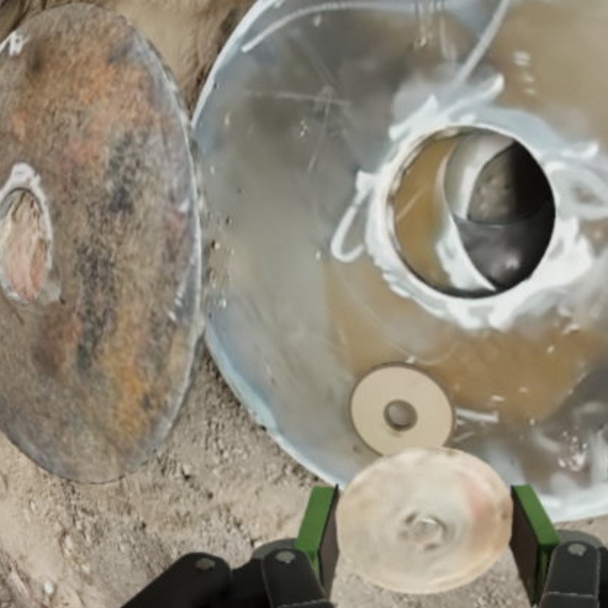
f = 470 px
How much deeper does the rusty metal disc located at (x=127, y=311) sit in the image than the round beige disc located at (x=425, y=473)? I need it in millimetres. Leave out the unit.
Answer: 148
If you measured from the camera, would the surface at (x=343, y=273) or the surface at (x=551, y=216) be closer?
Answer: surface at (x=551, y=216)
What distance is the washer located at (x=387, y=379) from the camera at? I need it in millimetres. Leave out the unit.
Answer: 252
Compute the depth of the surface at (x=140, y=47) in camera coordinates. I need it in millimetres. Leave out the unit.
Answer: 250
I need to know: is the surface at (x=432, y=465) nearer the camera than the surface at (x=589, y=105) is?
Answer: Yes
